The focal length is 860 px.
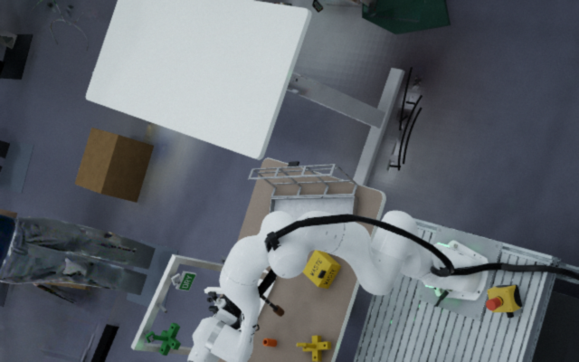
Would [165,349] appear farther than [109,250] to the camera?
No

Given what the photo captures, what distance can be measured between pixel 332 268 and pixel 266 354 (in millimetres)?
427

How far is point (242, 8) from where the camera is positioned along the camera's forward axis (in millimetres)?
3636

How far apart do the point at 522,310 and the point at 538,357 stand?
449 mm

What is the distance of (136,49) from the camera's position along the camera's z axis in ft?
13.46

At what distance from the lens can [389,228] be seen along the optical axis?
2301mm

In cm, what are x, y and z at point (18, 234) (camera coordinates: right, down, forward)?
(-134.4, 26.7, 428.6)

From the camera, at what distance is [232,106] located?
3.54m

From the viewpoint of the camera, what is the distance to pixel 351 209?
2.93m

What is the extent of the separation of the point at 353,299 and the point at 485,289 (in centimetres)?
43.8

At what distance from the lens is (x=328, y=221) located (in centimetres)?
232.7

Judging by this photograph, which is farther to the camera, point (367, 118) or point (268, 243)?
point (367, 118)

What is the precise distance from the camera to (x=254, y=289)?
2482mm

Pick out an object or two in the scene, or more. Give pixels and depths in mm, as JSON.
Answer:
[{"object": "grey container", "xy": [342, 205], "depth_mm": 2957}, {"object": "stand", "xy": [140, 338], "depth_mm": 2807}, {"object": "emergency stop button", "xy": [499, 296], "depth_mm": 2577}, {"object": "green holder", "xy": [171, 337], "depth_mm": 2836}, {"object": "sign", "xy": [186, 276], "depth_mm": 2786}, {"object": "desk", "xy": [217, 90], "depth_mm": 3628}]

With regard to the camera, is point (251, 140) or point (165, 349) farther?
point (251, 140)

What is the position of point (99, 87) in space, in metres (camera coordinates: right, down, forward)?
(-0.931, -0.460, 4.244)

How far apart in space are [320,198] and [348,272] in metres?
0.30

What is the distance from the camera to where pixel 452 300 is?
108.45 inches
